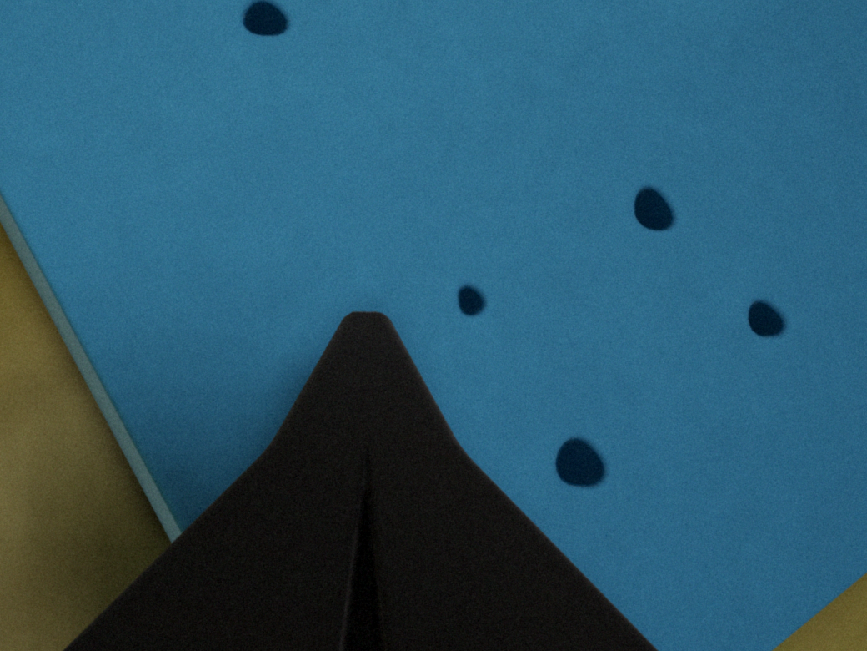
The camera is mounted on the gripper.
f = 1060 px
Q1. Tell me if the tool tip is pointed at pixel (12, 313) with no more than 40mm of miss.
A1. no

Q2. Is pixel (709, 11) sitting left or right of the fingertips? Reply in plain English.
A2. Right!

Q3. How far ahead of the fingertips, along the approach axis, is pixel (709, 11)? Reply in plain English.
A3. Pixel (709, 11): 86mm.

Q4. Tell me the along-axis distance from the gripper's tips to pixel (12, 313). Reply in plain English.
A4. Roughly 41mm ahead of the tips.

